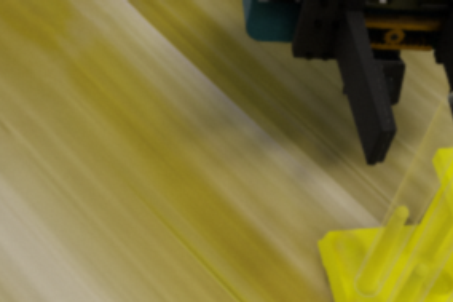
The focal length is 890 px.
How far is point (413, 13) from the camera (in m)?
0.427
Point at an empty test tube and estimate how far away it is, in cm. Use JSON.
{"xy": [442, 144], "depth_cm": 36.3}
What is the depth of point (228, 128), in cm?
53.7
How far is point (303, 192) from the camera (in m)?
0.520
